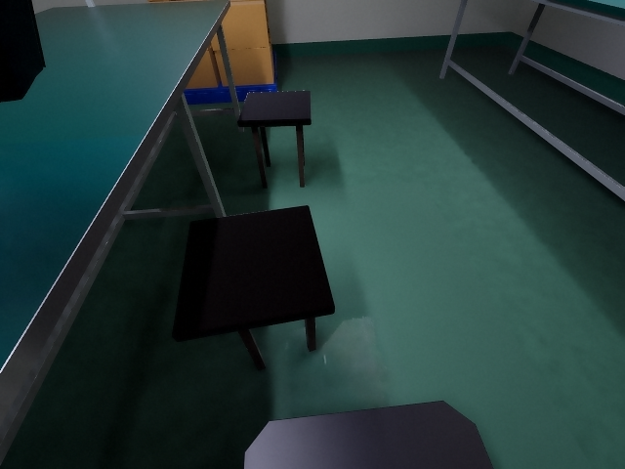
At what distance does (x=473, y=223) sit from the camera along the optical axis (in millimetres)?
1560

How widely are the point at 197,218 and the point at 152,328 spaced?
2.195 feet

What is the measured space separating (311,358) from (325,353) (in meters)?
0.060

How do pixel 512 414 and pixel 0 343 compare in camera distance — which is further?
pixel 512 414

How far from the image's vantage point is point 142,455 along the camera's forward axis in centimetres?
89.8

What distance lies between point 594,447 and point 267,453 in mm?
1031

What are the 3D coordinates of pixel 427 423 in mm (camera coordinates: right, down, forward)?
(303, 500, 739)

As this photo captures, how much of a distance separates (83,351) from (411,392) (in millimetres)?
1289

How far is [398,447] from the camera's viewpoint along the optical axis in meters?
0.706

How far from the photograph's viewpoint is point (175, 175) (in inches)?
76.07

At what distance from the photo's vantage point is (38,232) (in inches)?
16.06

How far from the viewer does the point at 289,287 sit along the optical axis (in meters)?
0.703

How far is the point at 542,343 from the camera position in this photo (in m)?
1.108

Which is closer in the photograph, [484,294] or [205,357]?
[205,357]

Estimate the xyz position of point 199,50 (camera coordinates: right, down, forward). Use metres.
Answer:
(-0.416, -0.678, 1.030)

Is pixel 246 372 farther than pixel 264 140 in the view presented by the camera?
No

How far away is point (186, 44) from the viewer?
1.073 meters
